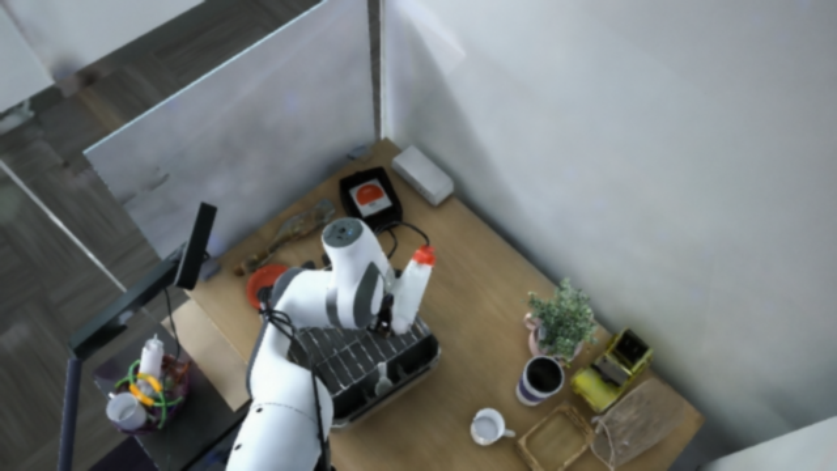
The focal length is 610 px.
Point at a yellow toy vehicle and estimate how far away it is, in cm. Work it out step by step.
Position in the image: (606, 381)
Endpoints: (583, 400), (640, 339)
Apparent span = sqrt((640 - 583)**2 + (400 - 339)**2) = 83 px
Physical span ~ 20.1 cm
Depth = focal length * physical span / apparent span = 610 * 20.1 / 83 = 147.7 cm
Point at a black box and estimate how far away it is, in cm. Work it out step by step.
Position in the image: (392, 211)
Endpoints: (344, 209), (394, 191)
Apparent span = sqrt((394 - 344)**2 + (209 - 191)**2) = 53 px
Physical span ~ 15.0 cm
Depth = focal length * physical span / apparent span = 610 * 15.0 / 53 = 172.6 cm
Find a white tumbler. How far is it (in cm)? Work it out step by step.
Position in the image: (549, 380)
Endpoints: (525, 367), (552, 395)
Apparent span = sqrt((552 - 525)**2 + (395 - 367)**2) = 39 px
Physical span ~ 8.3 cm
Depth = focal length * physical span / apparent span = 610 * 8.3 / 39 = 129.8 cm
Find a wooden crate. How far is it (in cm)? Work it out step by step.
Position in the image: (555, 440)
Endpoints: (529, 465), (583, 418)
Apparent span = sqrt((583 - 529)**2 + (465 - 418)**2) = 72 px
Physical span ~ 16.7 cm
Depth = focal length * physical span / apparent span = 610 * 16.7 / 72 = 141.5 cm
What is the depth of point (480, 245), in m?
1.695
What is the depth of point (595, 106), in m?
1.167
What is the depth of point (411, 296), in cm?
110.2
